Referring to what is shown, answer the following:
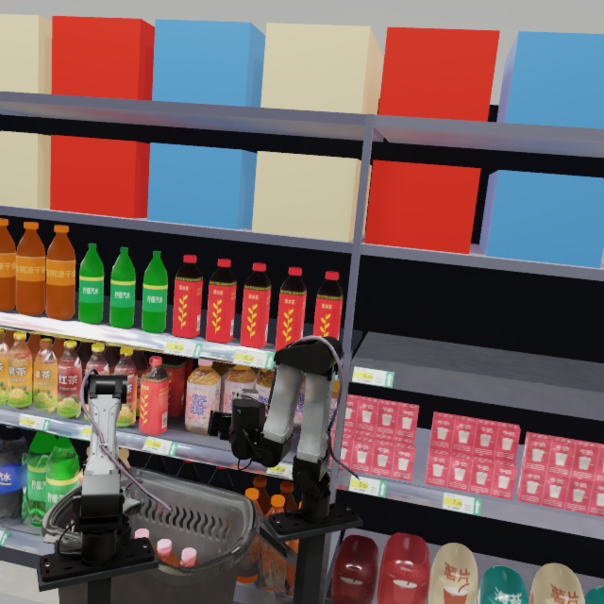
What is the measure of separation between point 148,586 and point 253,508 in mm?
331

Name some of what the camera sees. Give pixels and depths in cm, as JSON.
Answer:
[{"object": "dark red container", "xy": [353, 586], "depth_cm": 164.7}, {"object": "bottle", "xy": [294, 285], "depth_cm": 157.8}]

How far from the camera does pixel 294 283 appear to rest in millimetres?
1580

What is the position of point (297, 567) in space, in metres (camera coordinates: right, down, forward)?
(-0.010, 0.601, 1.385)

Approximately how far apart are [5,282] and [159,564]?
0.95 meters

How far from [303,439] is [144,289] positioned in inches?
25.70

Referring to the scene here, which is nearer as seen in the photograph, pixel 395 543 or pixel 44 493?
pixel 395 543

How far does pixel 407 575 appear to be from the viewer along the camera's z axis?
161.6 centimetres

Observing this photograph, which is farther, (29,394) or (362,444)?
(29,394)

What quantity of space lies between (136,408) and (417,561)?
2.953 ft

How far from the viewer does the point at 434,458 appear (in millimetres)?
1561

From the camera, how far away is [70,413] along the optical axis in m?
1.77

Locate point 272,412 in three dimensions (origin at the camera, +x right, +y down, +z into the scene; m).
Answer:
(-0.065, 0.241, 1.329)

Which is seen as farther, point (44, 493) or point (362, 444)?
point (44, 493)

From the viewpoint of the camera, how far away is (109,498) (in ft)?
3.69

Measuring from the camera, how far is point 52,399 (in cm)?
180.7

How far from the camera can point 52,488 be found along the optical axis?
180.7 centimetres

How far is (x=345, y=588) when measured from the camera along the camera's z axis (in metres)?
1.65
